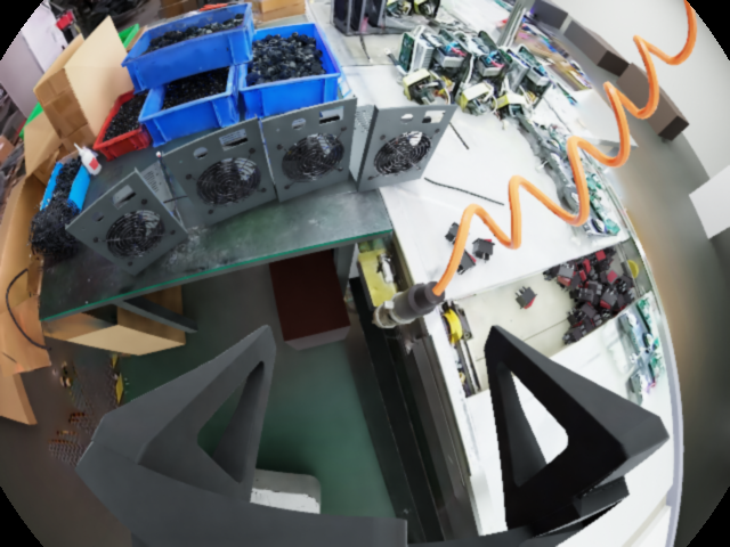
The grey panel at x=310, y=156 is at a depth of 0.362 m.
The orange coiled air hose at x=476, y=210 has a depth from the camera of 0.246 m.
The camera is separated from the dark red box at x=298, y=308 by 0.793 m.
